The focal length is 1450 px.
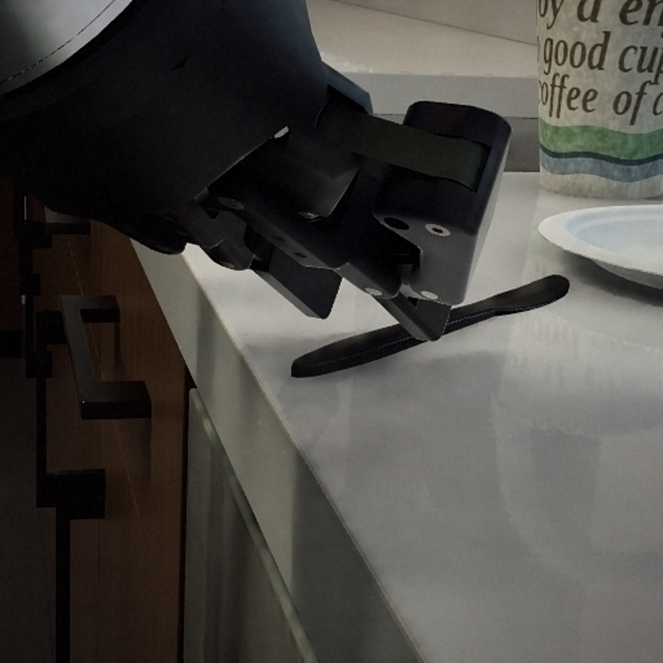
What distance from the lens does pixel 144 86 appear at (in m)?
0.260

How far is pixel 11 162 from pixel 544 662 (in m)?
0.135

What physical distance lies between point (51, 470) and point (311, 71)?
1773 millimetres

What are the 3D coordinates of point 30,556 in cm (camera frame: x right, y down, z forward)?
(-47.9, 35.8, 231.3)

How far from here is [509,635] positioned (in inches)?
9.65

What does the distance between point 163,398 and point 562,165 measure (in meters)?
0.219

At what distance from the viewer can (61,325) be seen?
1.456 metres

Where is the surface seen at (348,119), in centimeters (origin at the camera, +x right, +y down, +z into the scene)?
(0.4, -4.5, 30.6)

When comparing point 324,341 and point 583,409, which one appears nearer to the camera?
point 583,409

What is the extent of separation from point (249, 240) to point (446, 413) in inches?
2.80

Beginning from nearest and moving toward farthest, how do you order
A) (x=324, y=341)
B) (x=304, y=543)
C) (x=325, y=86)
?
(x=325, y=86)
(x=304, y=543)
(x=324, y=341)

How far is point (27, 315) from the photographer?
1.908 metres

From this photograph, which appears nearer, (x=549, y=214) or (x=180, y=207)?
(x=180, y=207)

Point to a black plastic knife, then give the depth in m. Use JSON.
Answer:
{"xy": [391, 334], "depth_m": 0.415}

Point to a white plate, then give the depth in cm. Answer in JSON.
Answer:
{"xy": [614, 247], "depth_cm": 56.3}

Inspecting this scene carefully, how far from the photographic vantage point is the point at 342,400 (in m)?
0.366

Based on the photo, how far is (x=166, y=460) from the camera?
26.13 inches

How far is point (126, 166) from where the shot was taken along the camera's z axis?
0.905 feet

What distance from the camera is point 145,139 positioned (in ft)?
0.888
